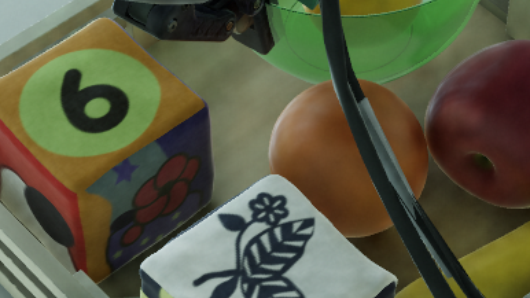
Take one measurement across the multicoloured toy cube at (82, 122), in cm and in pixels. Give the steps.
Physical size ≈ 10.3 cm
Endpoints: (37, 57), (163, 237)
Apparent size = √((163 − 37)² + (237 − 57)²) = 220 px
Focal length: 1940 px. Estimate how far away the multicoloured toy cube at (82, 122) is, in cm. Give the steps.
Depth = focal length × physical size ÷ apparent size = 1940 × 10.3 ÷ 220 = 90.8 cm
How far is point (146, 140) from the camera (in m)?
0.858
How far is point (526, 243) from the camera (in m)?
0.858
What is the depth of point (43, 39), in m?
0.942
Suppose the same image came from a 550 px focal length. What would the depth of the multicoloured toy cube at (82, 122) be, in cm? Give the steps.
Depth = focal length × physical size ÷ apparent size = 550 × 10.3 ÷ 220 = 25.8 cm
